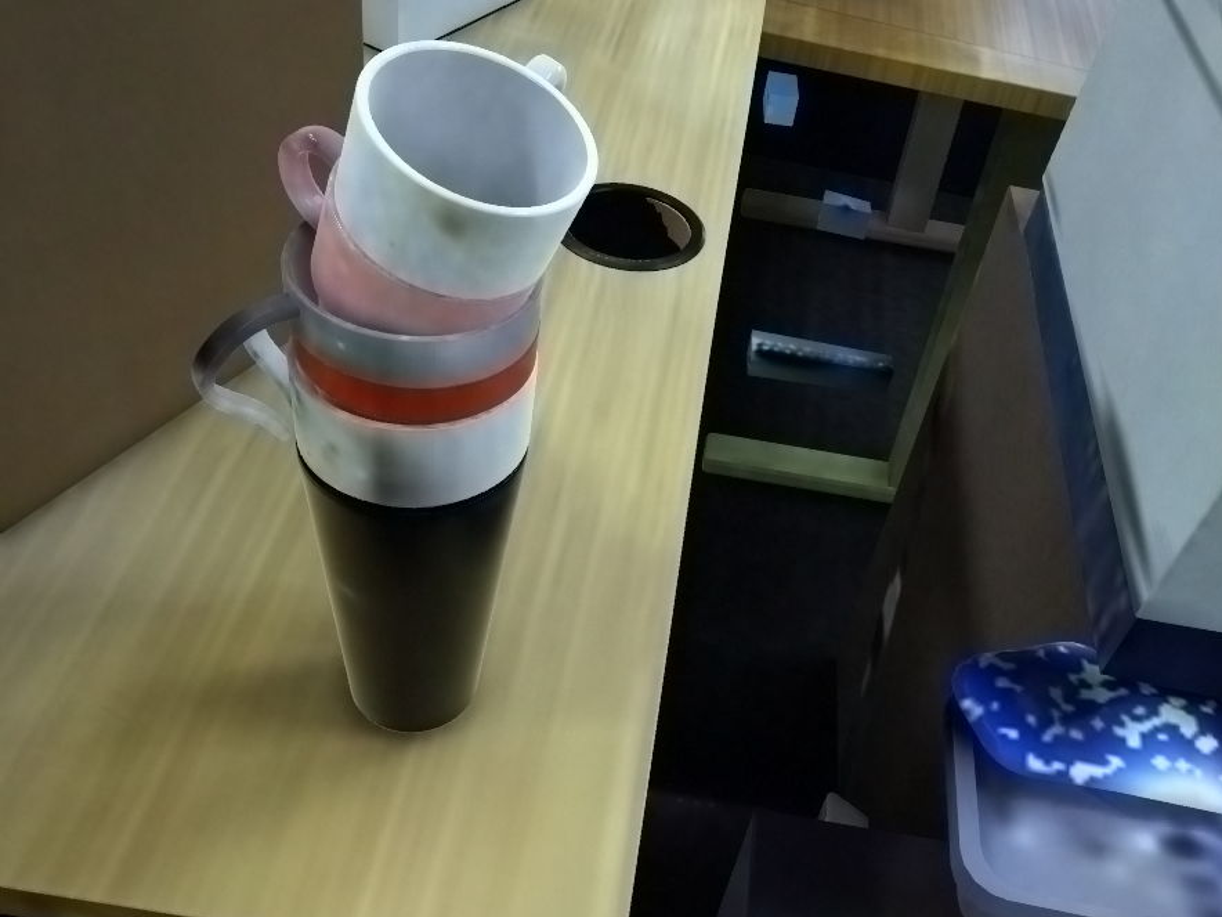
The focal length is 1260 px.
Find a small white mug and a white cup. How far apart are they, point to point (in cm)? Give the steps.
Small white mug: at (416, 152), depth ≈ 35.3 cm
White cup: at (427, 468), depth ≈ 36.7 cm
Gap in the image plane ≈ 8.9 cm
Depth gap = 36.7 − 35.3 = 1.4 cm
Total distance = √(gap in the image plane² + depth gap²) = √(8.9² + 1.4²) = 9.0 cm
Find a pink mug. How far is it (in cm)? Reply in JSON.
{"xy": [396, 299], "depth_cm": 32.7}
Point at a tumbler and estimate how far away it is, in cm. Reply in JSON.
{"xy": [396, 668], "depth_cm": 44.2}
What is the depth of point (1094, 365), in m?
0.827
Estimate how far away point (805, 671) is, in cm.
157.0
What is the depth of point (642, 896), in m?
1.317
